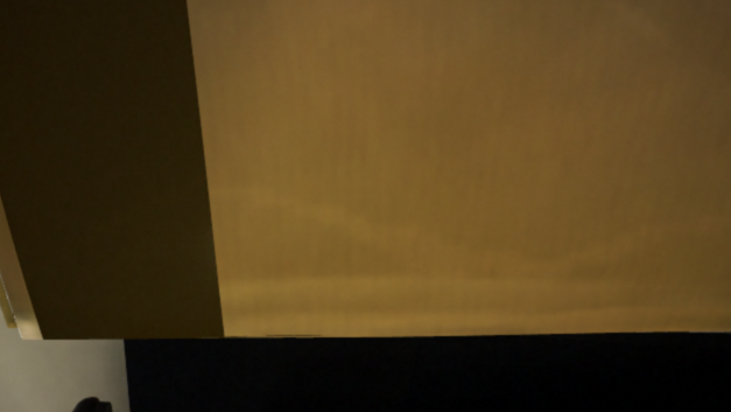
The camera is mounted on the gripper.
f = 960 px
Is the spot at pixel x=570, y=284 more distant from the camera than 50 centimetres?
no
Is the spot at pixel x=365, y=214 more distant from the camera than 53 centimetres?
no
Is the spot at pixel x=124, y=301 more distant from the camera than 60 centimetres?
no
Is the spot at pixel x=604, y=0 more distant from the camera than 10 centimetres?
yes
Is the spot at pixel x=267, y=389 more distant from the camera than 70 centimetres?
no
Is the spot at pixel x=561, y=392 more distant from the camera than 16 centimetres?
yes
